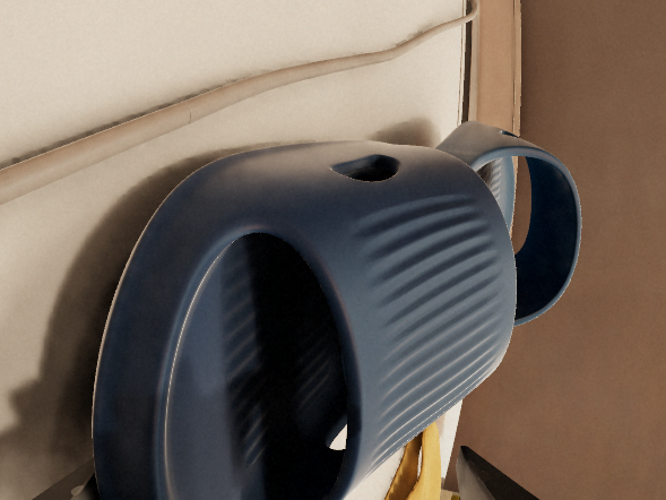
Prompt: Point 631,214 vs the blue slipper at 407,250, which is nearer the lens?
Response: The blue slipper at 407,250.

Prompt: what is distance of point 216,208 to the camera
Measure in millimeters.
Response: 104 millimeters.

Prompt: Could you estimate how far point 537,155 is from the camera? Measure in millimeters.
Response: 220 millimeters.

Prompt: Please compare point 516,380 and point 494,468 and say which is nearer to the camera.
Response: Point 494,468.

